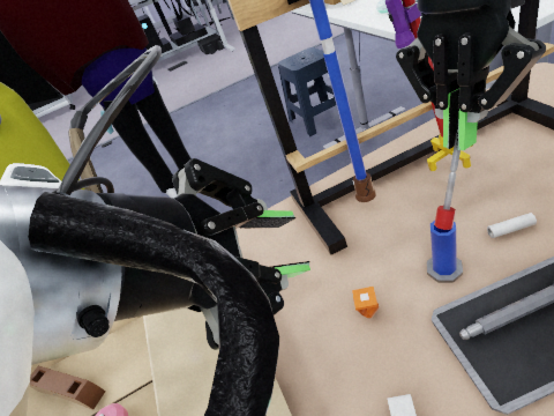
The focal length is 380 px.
Estimate depth: the stick at column 338, row 82. Measure in inches. No need to be exact. Write numbers in words.
Answer: Nineteen inches
Can you see whether the rack at column 334, row 242 or the red cylinder at column 446, row 223 is farther from the camera?
Answer: The rack
Checking: how far is the point at column 444, row 282 from my camera right now? Measure in inches. No need to be exact. Write numbers in words.
Answer: Nineteen inches
From where this photo was taken, how far away is the grey forked bar at column 516, row 311? Measure in inches. No need to be exact. Write numbers in words.
Answer: Sixteen inches
The red cylinder at column 446, row 223 and the rack at column 334, row 242: distance? Measure in inches. No need to be exact. Write numbers in words.
Answer: Eight inches
Is the point at column 181, row 184 less than 20 inches out from the lens?
Answer: Yes
Which of the point at column 420, row 106 and the point at column 241, row 281 is at the front, depth-wise?
Answer: The point at column 241, row 281
Of the point at column 267, row 356 and the point at column 455, row 245, which sits deeper in the scene?
Answer: The point at column 455, row 245
